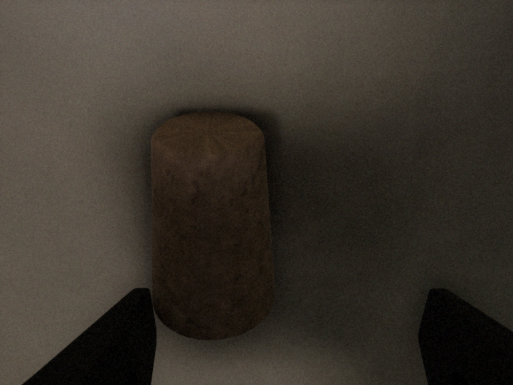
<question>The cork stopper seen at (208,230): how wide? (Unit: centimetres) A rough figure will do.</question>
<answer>2 cm</answer>
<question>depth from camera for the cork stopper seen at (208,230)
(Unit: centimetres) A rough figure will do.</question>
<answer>6 cm</answer>
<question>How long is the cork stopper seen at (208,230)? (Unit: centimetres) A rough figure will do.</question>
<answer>4 cm</answer>
